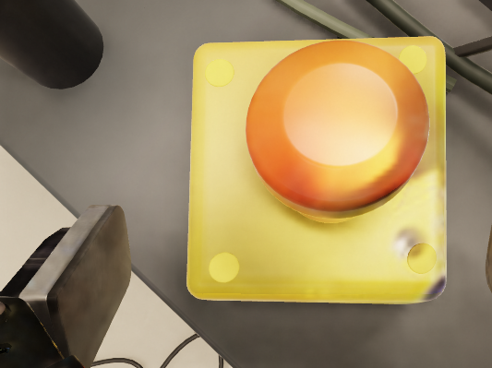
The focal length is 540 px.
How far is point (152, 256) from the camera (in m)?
0.196
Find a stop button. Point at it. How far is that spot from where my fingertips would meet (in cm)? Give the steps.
Where the fingertips would meet: pixel (307, 215), depth ~ 14.0 cm
Stop button: pixel (279, 194), depth ~ 11.4 cm
Ahead = object depth - fingertip depth = 11.4 - 14.0 = -2.6 cm
Right of the fingertips ~ -0.7 cm
Down from the fingertips ~ -0.6 cm
Straight-line distance = sqrt(ahead**2 + right**2 + down**2) = sqrt((-2.6)**2 + (-0.7)**2 + (-0.6)**2) = 2.8 cm
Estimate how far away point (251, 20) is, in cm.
20.7
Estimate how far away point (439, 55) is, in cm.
15.1
